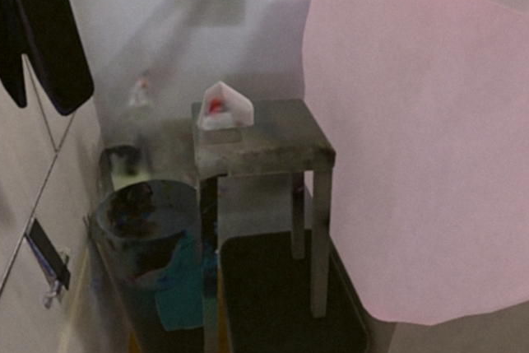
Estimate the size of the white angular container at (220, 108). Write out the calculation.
Physical span ≈ 8.2 cm
Opposite edges: (202, 105), (252, 105)
Span in the image = 252 - 202 = 50 px
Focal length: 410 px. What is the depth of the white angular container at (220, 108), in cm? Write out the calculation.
Distance = focal length · physical span / span in the image = 410 · 8.2 / 50 = 67.2 cm
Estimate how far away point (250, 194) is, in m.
1.283
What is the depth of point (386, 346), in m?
0.889
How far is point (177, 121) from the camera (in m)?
1.093
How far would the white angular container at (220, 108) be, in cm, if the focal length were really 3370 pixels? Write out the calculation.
Distance = focal length · physical span / span in the image = 3370 · 8.2 / 50 = 552.7 cm
